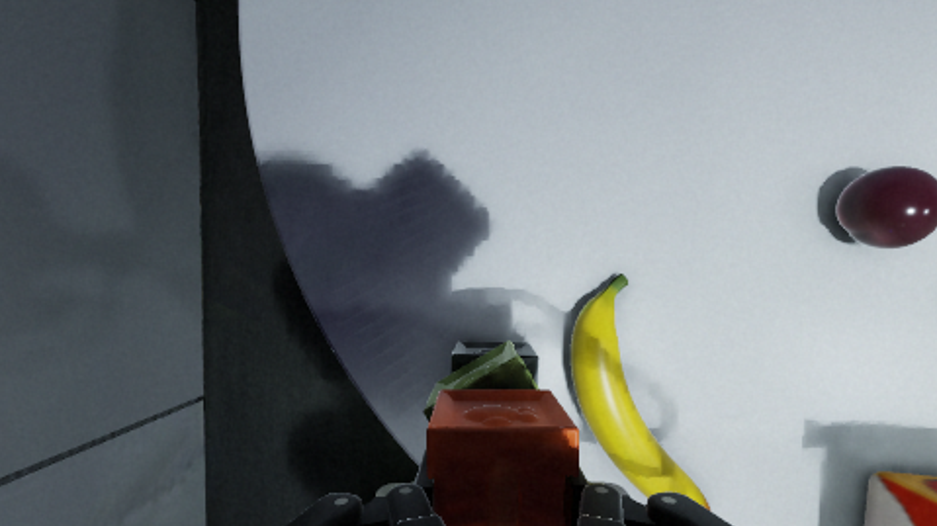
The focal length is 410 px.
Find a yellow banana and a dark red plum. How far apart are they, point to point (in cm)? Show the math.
Yellow banana: pixel (621, 444), depth ≈ 27.5 cm
Dark red plum: pixel (891, 204), depth ≈ 26.0 cm
Gap across the image ≈ 22.7 cm
Depth gap = 27.5 - 26.0 = 1.5 cm
Distance = √(gap across the image² + depth gap²) = √(22.7² + 1.5²) = 22.7 cm
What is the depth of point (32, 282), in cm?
64.8
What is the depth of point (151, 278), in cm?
88.1
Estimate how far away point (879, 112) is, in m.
0.301
